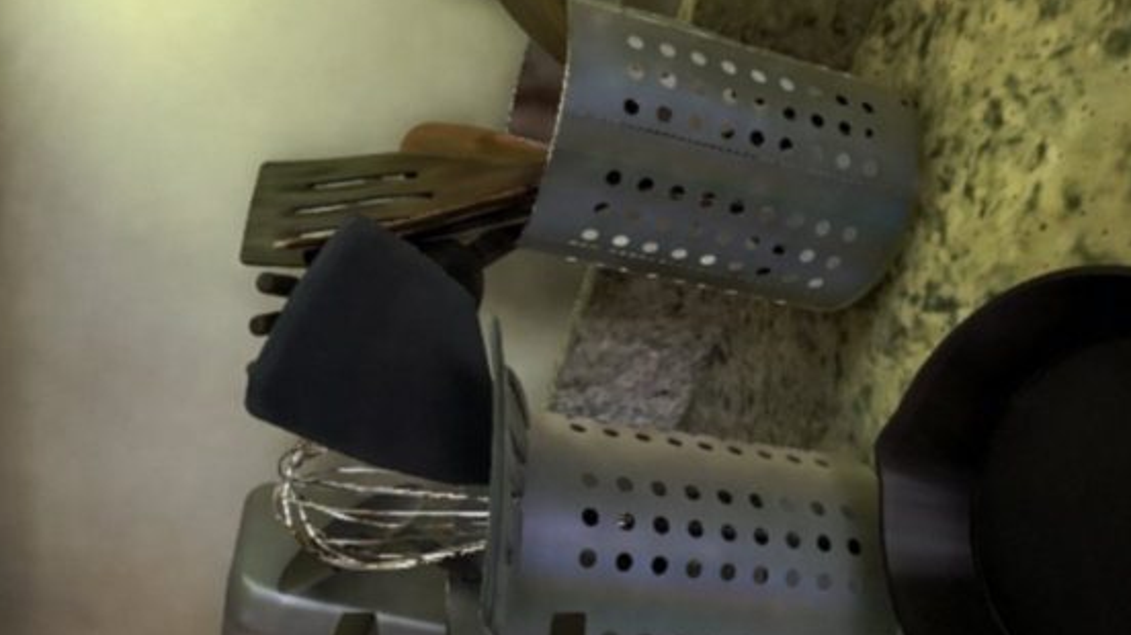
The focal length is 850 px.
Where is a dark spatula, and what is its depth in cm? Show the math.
Position in the image: (343, 373)
Endpoints: (356, 459), (438, 266)
Apparent span = sqrt((438 - 356)**2 + (459 - 266)**2) = 210 px
Physical span ~ 7.6 cm
Distance from the camera = focal length * physical span / apparent span = 850 * 7.6 / 210 = 30.8 cm
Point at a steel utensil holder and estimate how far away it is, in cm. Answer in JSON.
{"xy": [851, 191], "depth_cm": 39.0}
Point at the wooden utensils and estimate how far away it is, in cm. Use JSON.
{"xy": [457, 216], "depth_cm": 35.3}
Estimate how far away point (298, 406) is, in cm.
29.0
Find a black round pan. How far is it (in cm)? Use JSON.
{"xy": [1119, 461], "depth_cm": 28.1}
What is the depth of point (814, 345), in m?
0.468
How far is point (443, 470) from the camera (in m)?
0.330
